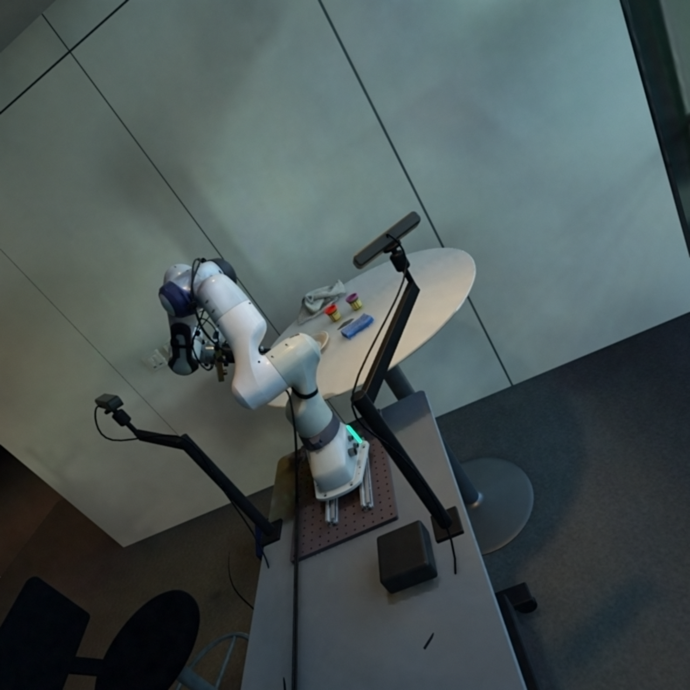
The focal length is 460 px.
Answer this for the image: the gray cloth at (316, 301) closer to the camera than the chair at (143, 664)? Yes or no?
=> no
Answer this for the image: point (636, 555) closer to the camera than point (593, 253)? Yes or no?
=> yes
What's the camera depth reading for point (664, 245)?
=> 2.19 metres
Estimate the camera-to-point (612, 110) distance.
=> 1.92 metres
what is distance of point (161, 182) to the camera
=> 2.15 metres
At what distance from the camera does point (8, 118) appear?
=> 2.05 metres
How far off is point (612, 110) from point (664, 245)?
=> 0.70 metres
